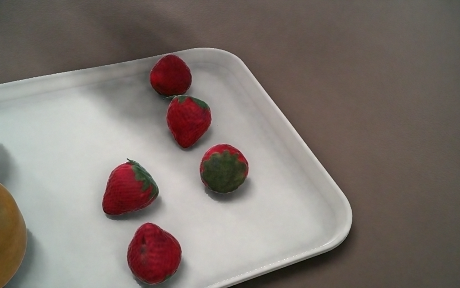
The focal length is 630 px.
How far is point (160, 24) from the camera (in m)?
0.57
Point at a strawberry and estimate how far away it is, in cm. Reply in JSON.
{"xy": [188, 119], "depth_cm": 43.2}
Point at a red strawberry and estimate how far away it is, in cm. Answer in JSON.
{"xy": [170, 82], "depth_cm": 47.1}
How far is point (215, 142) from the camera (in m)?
0.45
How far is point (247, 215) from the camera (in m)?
0.41
